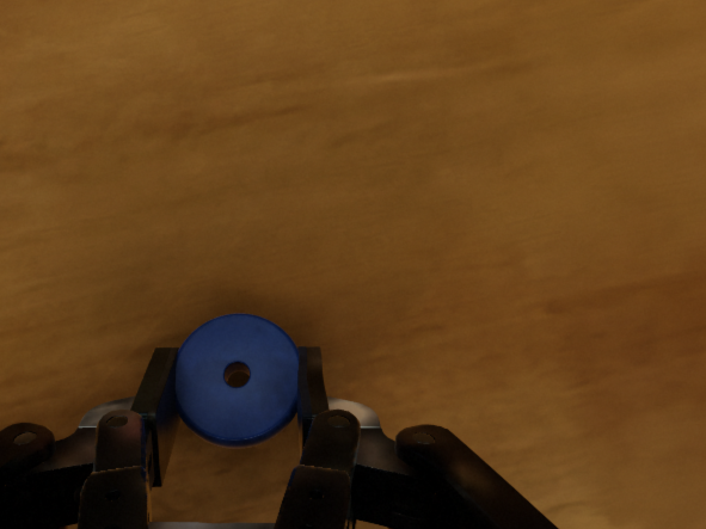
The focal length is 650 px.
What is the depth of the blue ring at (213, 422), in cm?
18.3
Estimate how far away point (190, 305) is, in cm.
21.1
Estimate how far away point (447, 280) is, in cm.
21.0
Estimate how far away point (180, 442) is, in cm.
21.2
